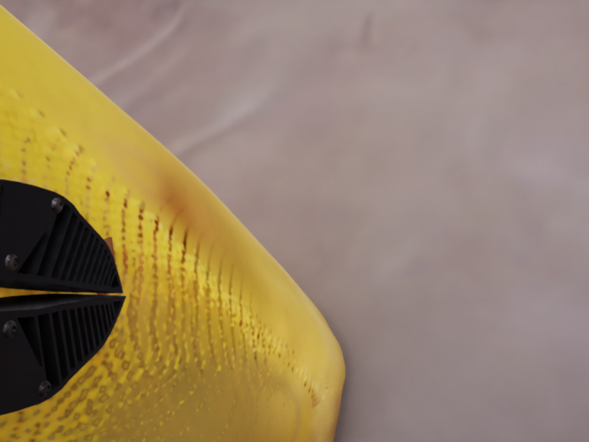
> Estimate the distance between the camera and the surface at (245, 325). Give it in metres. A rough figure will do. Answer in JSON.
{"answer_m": 0.30}
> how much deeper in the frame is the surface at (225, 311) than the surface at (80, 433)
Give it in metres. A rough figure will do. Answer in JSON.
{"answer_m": 0.08}
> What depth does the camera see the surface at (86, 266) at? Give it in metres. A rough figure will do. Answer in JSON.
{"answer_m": 0.16}
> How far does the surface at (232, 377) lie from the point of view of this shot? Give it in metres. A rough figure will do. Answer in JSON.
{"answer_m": 0.29}
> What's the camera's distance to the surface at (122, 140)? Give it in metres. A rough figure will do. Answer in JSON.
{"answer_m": 0.24}
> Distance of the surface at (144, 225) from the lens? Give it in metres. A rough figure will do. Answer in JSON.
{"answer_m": 0.23}
